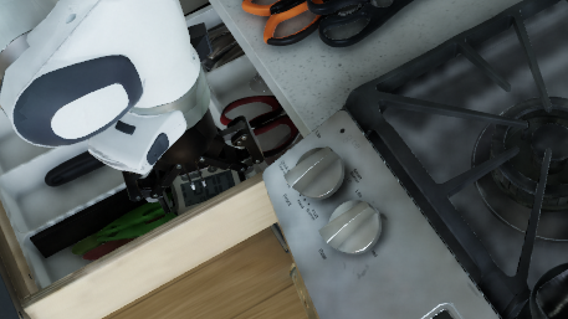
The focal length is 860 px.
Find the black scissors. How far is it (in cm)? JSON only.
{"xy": [374, 10], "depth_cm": 94.4}
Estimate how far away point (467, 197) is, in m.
0.88
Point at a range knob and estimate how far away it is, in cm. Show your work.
Pixel: (356, 224)
Opposite edges: (336, 249), (372, 206)
Span in pixels = √((372 − 336)² + (249 − 206)²) = 56 px
Actual span ≈ 5.4 cm
Distance from the camera = focal length × actual span / span in pixels = 860 × 5.4 / 56 = 82.9 cm
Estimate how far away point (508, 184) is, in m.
0.84
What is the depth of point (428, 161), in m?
0.90
